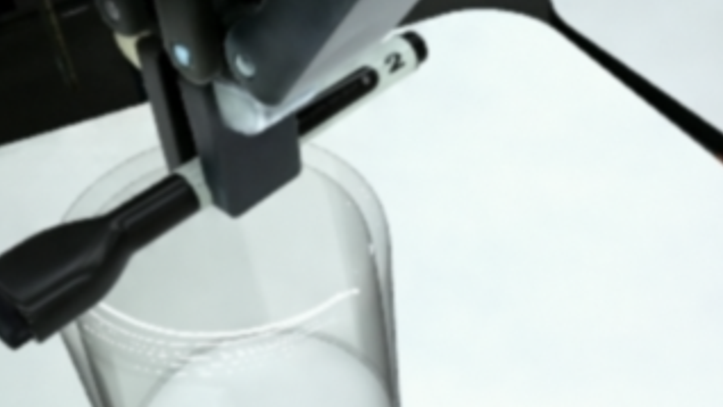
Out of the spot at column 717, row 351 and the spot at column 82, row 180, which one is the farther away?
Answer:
The spot at column 82, row 180.
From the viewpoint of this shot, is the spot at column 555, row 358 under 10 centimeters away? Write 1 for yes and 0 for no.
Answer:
0
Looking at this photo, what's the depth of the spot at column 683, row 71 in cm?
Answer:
Approx. 38.4 centimeters.
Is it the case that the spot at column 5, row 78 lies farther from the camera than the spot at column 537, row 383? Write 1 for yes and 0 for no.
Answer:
1
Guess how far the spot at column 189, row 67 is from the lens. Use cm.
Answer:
Approx. 16.0 centimeters.
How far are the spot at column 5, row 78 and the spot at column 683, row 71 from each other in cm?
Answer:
Approx. 131.9 centimeters.
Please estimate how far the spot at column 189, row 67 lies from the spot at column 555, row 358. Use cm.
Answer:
Approx. 16.8 centimeters.
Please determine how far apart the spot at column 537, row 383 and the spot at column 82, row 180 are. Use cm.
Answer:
Approx. 19.3 centimeters.
